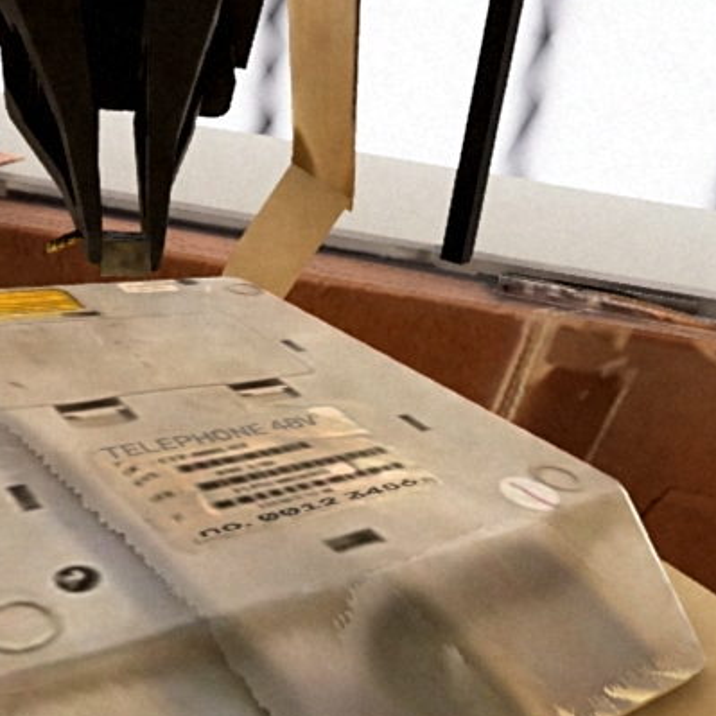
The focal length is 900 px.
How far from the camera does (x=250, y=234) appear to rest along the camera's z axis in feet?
1.57

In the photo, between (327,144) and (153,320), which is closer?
(153,320)

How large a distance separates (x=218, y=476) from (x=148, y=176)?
9.5 cm

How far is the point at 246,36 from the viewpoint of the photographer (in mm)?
323

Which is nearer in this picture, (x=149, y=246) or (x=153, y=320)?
(x=149, y=246)

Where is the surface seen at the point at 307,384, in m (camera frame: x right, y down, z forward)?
(-0.015, 0.009, 0.265)

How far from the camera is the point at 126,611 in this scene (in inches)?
6.07

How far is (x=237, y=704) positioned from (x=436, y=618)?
0.05m

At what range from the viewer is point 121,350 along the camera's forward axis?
269 millimetres

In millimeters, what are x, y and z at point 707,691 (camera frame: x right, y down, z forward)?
(86, 81, 211)

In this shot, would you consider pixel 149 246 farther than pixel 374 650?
Yes

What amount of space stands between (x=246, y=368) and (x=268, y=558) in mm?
102

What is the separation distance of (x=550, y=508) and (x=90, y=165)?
5.84 inches

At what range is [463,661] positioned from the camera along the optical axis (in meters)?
0.18

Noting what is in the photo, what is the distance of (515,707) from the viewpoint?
6.98 inches

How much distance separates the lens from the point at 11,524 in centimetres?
17.4

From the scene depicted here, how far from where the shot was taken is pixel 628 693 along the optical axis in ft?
0.64
